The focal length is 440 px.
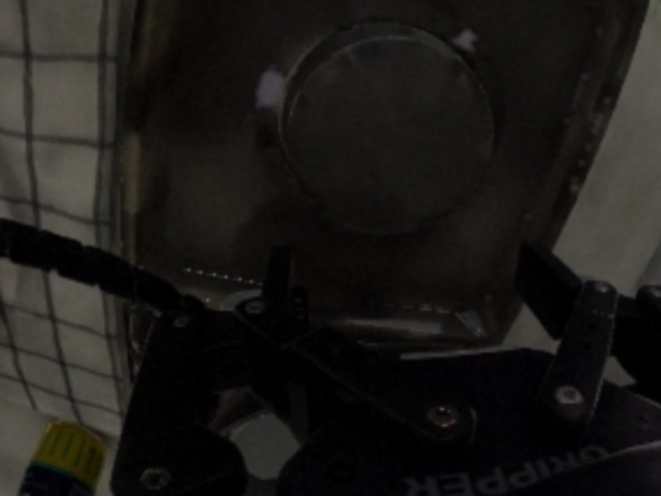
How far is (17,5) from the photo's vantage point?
5.12 inches

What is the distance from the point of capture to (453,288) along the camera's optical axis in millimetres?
256

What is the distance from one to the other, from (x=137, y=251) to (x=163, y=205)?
0.027 meters

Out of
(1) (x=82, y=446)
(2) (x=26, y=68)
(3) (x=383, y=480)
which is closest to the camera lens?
(3) (x=383, y=480)

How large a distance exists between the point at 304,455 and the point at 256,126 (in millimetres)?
156

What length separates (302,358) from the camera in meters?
0.089

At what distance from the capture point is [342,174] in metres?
0.178

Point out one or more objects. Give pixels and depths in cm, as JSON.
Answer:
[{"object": "stove burner", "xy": [376, 137], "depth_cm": 16.9}]

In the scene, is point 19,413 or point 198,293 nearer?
point 198,293

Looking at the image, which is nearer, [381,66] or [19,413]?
[381,66]

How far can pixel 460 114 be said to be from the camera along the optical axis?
6.55 inches

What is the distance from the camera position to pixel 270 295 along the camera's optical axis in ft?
0.401

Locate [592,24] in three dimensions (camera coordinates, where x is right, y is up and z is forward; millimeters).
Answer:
(131, 110, 173)

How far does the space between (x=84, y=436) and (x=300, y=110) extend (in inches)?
11.13

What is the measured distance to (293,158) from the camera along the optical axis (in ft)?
0.572

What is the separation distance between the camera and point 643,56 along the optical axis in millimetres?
161

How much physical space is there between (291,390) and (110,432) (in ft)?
0.850

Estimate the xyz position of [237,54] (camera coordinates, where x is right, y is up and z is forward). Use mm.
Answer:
(-42, 85, 180)
